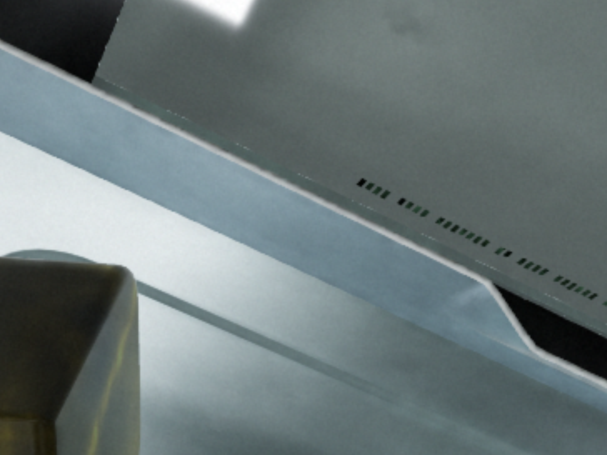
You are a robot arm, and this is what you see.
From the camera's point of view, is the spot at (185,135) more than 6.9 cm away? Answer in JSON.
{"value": true}
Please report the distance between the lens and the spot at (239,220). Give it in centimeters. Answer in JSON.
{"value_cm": 16.2}
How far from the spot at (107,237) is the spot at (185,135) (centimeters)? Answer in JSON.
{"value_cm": 3.7}
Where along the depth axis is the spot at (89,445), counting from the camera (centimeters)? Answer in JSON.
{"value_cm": 5.2}
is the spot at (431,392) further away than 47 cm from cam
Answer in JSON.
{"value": false}
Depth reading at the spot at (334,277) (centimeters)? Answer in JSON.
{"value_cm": 16.9}
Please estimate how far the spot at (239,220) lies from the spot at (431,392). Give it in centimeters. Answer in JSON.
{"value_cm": 5.4}
